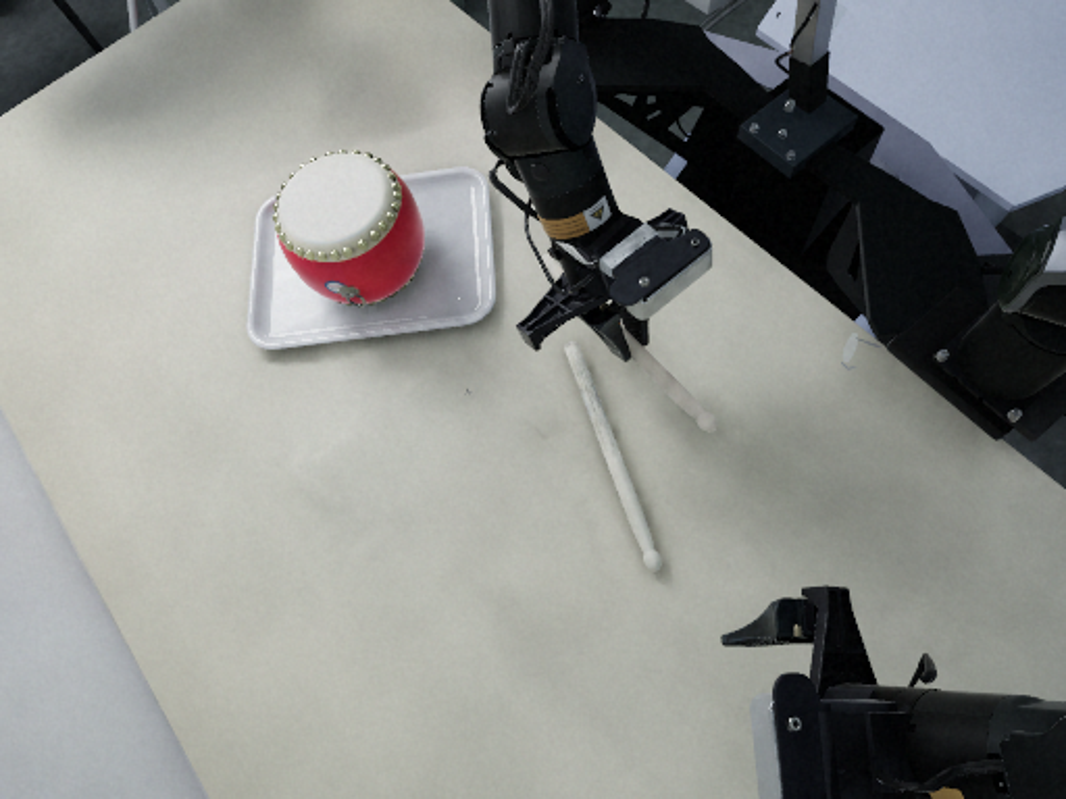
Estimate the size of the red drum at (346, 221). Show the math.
True size: about 15.0 cm
Edges: (314, 157), (386, 301)
Apparent size = sqrt((386 - 314)^2 + (301 - 157)^2) = 161 px
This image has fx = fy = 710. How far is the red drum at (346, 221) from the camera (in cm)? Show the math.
Depth = focal length * true size / apparent size = 710 * 15.0 / 161 = 66.1 cm
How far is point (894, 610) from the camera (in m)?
0.573
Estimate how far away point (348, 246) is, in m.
0.639
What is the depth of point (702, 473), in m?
0.633
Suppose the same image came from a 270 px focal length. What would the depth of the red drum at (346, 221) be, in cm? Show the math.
Depth = focal length * true size / apparent size = 270 * 15.0 / 161 = 25.2 cm
